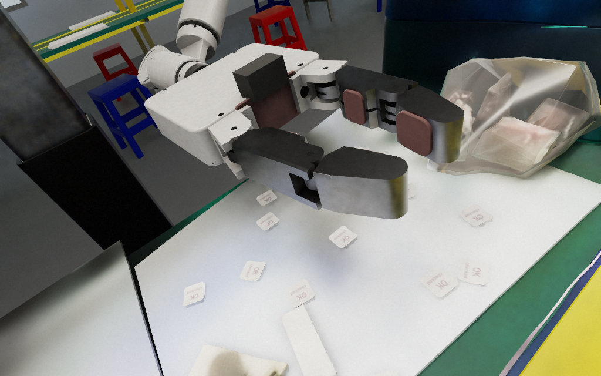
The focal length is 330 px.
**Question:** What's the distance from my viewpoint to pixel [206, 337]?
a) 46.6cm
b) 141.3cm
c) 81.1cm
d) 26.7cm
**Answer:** d

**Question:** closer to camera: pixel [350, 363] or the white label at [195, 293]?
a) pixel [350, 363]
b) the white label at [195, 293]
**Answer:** a

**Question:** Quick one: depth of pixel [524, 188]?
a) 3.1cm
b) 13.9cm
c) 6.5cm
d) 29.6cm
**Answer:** d

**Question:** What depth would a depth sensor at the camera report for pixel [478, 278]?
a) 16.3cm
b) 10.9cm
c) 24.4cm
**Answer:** c

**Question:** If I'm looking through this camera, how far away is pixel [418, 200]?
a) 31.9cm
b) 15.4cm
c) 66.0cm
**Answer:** a

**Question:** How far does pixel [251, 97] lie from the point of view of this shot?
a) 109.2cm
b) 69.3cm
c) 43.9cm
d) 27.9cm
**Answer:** d

